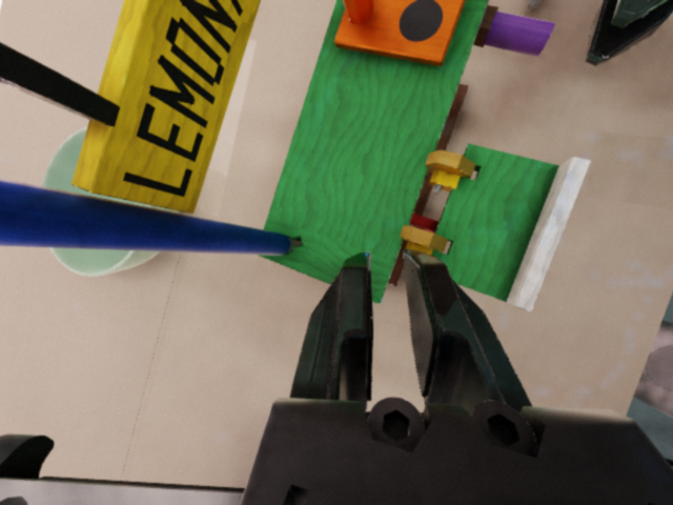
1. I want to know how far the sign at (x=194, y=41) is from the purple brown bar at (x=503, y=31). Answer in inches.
6.0 in
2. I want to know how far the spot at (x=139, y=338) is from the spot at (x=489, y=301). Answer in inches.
13.9 in
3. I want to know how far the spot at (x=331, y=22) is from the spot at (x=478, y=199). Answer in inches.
5.2 in
